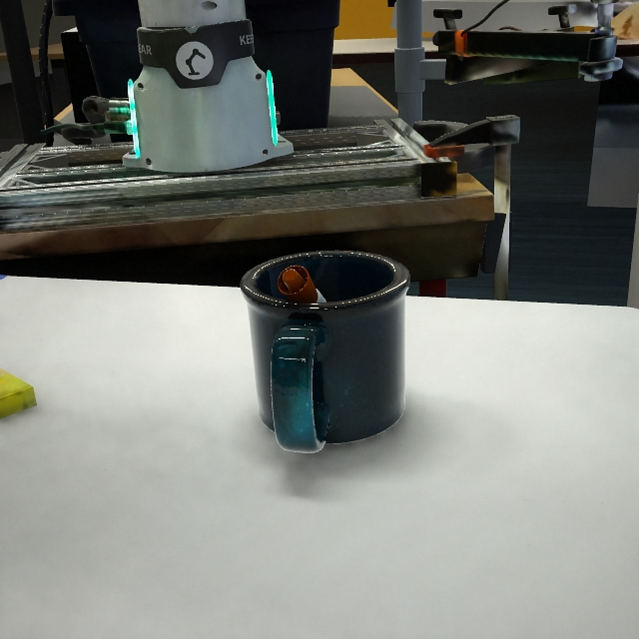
[request] what is distance of the dark teal cup at (299, 352) to the camera
Use inches. Tell me briefly.
[reply] The z-distance from the camera to the dark teal cup at (299, 352) is 17.5 inches.
[request] Depth reading at pixel (91, 347) in inches? Tell me briefly.
[reply] The depth of pixel (91, 347) is 25.7 inches.
[request] Which one is closer to the lens, pixel (347, 445) or pixel (5, 638), in this image? Tell me briefly.
[reply] Comparing pixel (347, 445) with pixel (5, 638), the nearer to the camera is pixel (5, 638).
[request] What's the distance to pixel (441, 185) from the camera position in inches? Tell me briefly.
[reply] Pixel (441, 185) has a depth from the camera of 34.0 inches.
[request] the depth at pixel (40, 524) in inches? Tell me briefly.
[reply] The camera sees pixel (40, 524) at a depth of 17.3 inches.
[request] From this vantage point, how far off is pixel (459, 327) in inches? Tell me briefly.
[reply] From where the picture was taken, pixel (459, 327) is about 25.6 inches away.
[request] From where this photo was taken, how far away is pixel (301, 582) in inches? Tell me briefly.
[reply] In camera coordinates, pixel (301, 582) has a depth of 15.3 inches.
[request] dist the dark teal cup at (299, 352) to pixel (5, 638) in inches? Tell me briefly.
[reply] distance from the dark teal cup at (299, 352) to pixel (5, 638) is roughly 7.7 inches
